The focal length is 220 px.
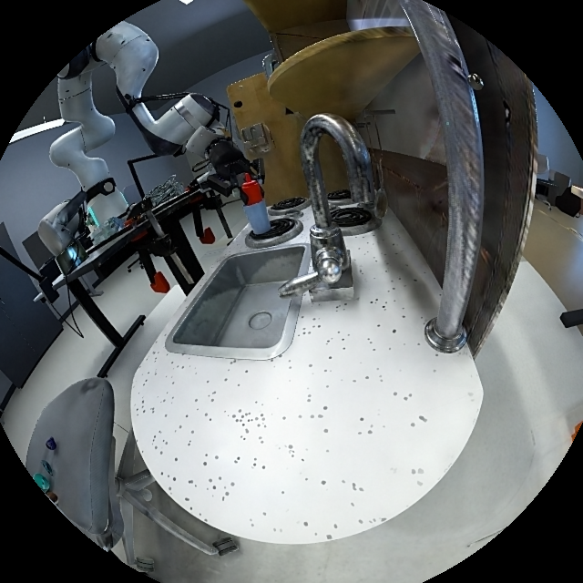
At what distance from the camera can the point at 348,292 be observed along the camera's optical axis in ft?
0.798

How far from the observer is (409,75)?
4.01 inches

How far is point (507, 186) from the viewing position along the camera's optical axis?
2.94 inches

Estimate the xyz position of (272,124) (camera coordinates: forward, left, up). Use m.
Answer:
(0.539, 0.057, 0.513)

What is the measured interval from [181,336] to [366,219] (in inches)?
14.66

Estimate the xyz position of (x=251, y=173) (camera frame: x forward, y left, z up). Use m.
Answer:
(0.410, 0.083, 0.246)

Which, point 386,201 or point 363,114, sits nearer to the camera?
point 363,114

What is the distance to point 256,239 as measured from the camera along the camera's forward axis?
1.455ft

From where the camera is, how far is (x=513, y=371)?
492 millimetres

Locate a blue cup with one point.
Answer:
(261, 227)

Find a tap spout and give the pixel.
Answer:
(352,145)

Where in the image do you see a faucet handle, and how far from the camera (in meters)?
(332,265), 0.218 meters

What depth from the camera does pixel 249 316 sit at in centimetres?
37.9

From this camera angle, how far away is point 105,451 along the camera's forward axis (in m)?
0.252

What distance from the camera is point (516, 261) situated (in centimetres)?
8.4

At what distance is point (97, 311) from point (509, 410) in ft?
6.806

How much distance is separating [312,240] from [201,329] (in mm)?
219

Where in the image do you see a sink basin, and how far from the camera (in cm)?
[251, 312], 38.5 cm

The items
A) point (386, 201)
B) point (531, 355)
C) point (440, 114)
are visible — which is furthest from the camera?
point (531, 355)

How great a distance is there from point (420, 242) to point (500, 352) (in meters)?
0.779

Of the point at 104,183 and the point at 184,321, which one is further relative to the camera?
the point at 104,183
